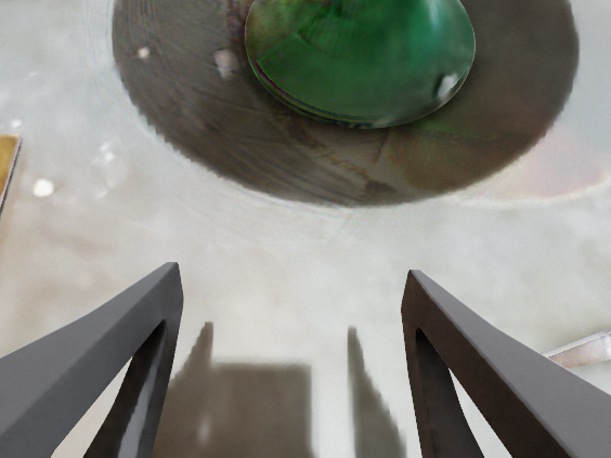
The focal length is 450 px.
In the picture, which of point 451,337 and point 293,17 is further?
point 293,17

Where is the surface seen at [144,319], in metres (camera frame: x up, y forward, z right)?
(-0.018, 0.090, -0.032)

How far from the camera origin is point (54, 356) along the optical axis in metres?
0.066

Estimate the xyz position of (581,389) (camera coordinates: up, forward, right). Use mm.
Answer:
(-22, 63, 38)

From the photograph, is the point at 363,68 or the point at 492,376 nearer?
the point at 492,376

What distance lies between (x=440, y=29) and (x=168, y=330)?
228 millimetres

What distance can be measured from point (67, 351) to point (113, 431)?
35 millimetres

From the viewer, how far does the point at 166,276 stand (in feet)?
0.335

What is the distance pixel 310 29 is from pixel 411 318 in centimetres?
18.6

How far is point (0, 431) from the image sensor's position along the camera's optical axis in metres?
0.050

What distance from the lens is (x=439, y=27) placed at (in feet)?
0.829

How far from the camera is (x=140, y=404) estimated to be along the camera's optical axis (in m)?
0.096

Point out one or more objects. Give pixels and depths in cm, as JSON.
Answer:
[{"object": "cake stand", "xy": [353, 74], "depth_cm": 24.0}]

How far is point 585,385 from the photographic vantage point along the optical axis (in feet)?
0.209

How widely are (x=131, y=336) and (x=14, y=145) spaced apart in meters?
0.202

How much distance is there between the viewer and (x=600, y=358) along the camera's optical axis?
19.4 cm

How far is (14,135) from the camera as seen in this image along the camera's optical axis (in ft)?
0.772

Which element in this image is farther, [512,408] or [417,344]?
[417,344]
